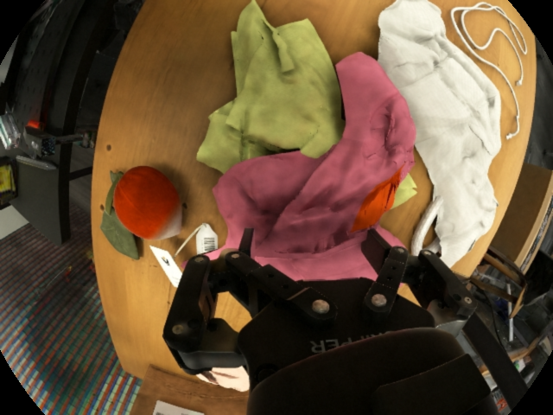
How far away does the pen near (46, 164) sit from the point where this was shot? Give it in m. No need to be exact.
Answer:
0.15m
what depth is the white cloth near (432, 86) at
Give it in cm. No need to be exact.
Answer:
13cm
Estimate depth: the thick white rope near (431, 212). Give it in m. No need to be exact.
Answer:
0.20m
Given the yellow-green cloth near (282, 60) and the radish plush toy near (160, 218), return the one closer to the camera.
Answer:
The yellow-green cloth
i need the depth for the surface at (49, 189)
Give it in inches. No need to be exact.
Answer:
7in
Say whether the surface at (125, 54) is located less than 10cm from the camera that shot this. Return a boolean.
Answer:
False
